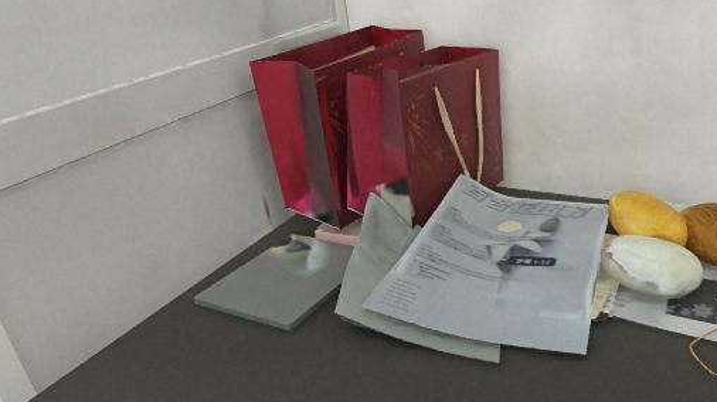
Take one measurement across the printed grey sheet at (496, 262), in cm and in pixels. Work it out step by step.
Physical size ≈ 20.9 cm
Endpoints: (411, 245), (596, 283)
Apparent size = √((596 − 411)² + (283 − 245)²) = 189 px
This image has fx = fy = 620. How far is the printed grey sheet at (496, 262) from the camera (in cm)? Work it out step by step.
Depth = focal length × physical size ÷ apparent size = 620 × 20.9 ÷ 189 = 68.6 cm
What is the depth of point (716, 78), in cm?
81.1
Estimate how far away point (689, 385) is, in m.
0.538
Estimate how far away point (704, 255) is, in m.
0.699
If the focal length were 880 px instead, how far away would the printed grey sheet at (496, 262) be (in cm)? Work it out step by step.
Depth = focal length × physical size ÷ apparent size = 880 × 20.9 ÷ 189 = 97.3 cm
